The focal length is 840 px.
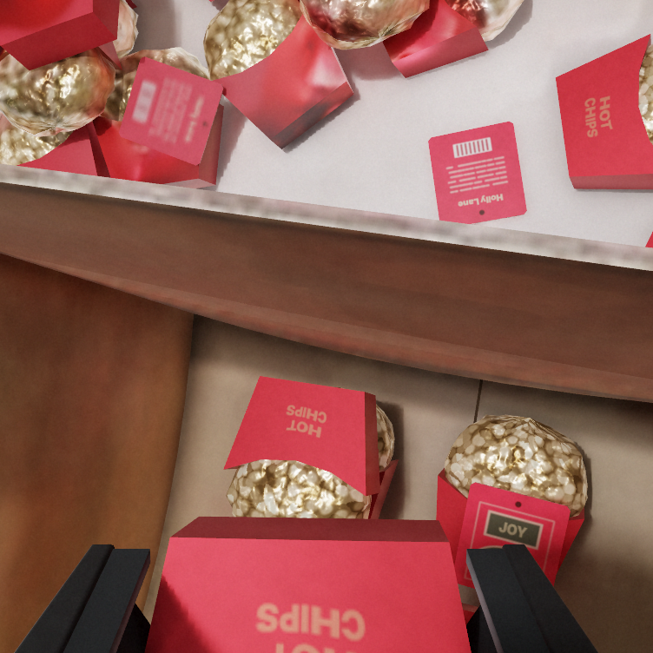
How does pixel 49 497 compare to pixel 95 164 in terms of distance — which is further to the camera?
pixel 95 164

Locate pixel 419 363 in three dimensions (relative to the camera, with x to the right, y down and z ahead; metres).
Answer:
(0.048, 0.019, 0.432)

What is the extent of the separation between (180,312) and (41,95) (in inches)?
5.82

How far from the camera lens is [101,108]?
500mm

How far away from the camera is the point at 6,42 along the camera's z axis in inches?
17.95

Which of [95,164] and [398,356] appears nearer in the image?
[398,356]

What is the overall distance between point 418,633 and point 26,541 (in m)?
0.275

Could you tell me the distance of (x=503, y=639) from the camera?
0.142 meters

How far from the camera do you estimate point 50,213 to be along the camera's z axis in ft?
0.675

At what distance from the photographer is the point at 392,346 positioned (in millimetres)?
354

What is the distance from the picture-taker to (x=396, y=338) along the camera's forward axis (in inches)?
11.98

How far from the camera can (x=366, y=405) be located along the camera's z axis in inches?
16.61

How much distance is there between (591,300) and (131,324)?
12.48 inches

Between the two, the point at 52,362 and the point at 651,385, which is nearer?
the point at 651,385

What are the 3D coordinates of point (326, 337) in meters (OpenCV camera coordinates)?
(0.000, 0.005, 0.384)

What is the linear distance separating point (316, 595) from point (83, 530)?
0.298m

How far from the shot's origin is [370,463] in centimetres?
42.3
